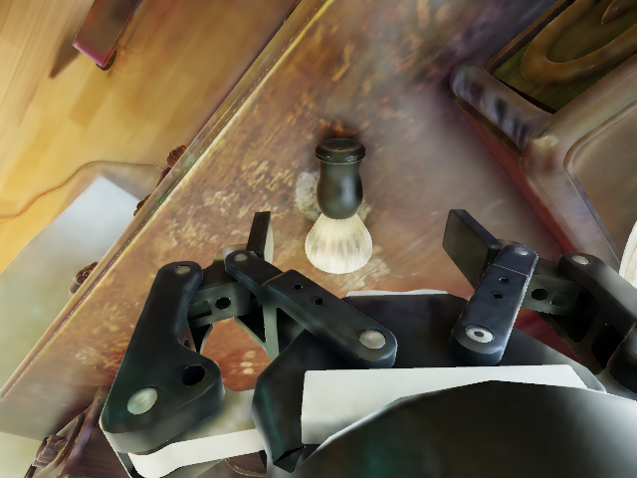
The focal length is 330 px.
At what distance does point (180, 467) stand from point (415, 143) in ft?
0.803

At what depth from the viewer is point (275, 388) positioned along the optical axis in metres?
0.073

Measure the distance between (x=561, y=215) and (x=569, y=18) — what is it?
0.115 m

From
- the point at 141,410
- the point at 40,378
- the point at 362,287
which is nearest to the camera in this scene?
the point at 141,410

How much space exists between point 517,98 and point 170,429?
200 mm

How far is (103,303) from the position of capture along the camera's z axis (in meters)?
0.351

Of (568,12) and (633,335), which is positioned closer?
(633,335)

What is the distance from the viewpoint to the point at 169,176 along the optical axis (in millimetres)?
270

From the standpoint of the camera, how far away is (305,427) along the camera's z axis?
0.205 ft

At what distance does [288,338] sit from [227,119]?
186 mm

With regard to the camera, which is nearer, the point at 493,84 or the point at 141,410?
the point at 141,410

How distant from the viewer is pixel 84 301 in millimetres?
348

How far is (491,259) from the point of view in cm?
12.9

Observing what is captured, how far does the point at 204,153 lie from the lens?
0.253 m

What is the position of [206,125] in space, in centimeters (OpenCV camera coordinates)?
(-8.4, -8.5, 24.9)

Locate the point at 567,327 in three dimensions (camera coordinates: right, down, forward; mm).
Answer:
(90, 32, 119)

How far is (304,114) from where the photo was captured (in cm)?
23.8
